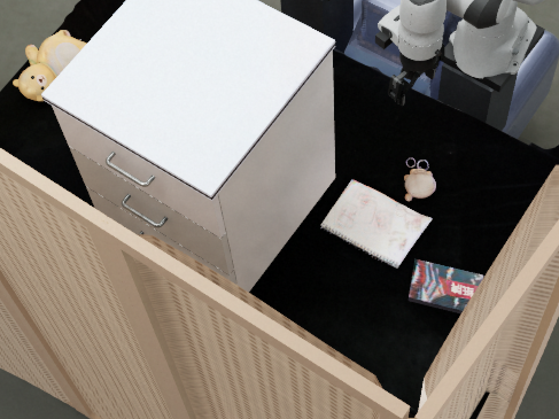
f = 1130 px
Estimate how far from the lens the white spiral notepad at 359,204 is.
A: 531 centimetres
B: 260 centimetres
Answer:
B: 260 centimetres
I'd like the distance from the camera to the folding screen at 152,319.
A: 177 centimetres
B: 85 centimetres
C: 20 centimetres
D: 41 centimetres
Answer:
A: 177 centimetres
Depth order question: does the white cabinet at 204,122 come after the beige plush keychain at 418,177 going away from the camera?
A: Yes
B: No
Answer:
B: No
